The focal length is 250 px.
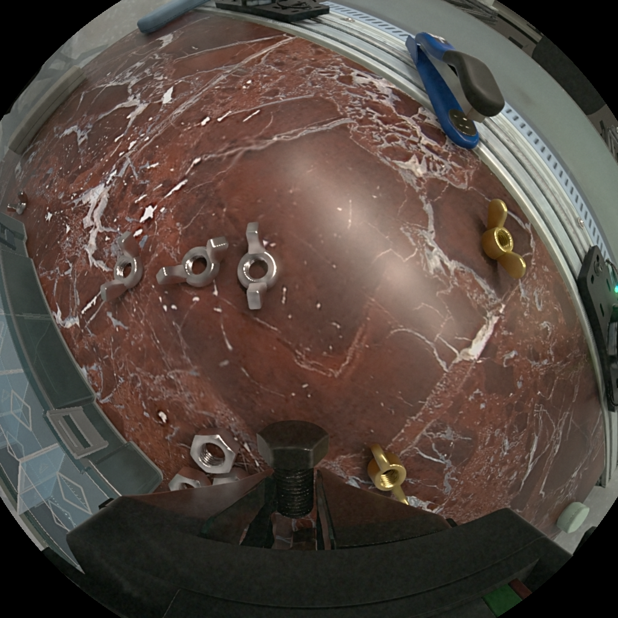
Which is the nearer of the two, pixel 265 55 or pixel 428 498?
pixel 428 498

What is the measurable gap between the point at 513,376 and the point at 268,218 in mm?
188

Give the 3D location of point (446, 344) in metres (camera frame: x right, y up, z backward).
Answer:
(0.079, -0.020, -0.126)

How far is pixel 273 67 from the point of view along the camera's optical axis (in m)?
0.142

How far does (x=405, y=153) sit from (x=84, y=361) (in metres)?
0.262

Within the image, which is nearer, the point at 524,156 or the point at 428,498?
the point at 428,498

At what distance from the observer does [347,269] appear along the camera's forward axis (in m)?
0.128

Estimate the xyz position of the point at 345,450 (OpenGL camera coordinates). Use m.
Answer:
(0.020, -0.078, -0.121)

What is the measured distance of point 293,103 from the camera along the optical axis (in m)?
0.138

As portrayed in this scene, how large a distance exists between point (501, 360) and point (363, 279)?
10.8cm

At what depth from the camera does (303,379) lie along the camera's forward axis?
0.123m

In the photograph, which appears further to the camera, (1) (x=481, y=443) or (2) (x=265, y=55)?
(2) (x=265, y=55)

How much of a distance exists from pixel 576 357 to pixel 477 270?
0.492ft

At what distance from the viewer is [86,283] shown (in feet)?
0.411

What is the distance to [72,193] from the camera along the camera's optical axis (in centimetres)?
13.1

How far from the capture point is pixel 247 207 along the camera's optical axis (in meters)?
0.130

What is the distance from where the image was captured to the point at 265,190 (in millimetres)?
131
